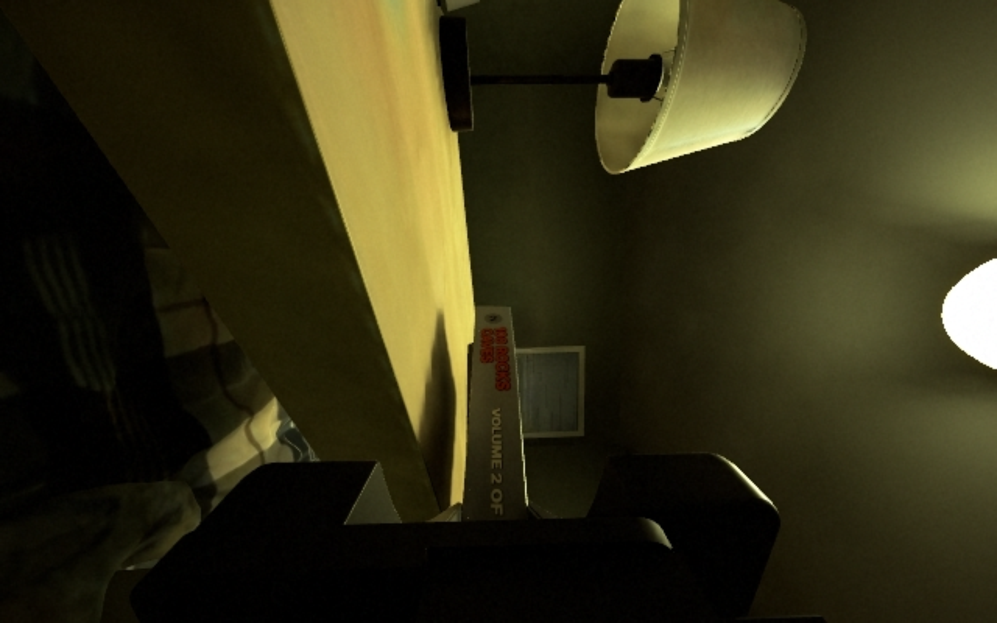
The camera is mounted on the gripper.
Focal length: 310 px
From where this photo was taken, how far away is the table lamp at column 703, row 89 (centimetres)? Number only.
33.6
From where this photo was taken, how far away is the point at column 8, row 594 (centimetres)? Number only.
22.3
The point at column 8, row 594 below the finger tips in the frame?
yes
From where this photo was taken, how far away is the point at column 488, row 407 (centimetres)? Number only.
16.9
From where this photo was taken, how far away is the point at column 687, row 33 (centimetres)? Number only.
30.6
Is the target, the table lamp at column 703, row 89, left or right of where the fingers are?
right
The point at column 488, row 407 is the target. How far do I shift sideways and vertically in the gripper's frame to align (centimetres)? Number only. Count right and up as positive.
-0.1, 2.9
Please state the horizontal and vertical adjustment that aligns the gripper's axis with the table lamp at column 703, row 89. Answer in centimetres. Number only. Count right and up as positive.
23.5, 25.9
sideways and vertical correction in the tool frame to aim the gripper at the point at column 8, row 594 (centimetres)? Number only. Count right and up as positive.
-35.0, -13.2
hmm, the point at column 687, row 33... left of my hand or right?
right
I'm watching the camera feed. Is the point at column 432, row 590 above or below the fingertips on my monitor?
below
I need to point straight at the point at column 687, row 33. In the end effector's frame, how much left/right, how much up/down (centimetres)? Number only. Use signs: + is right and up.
19.8, 30.0
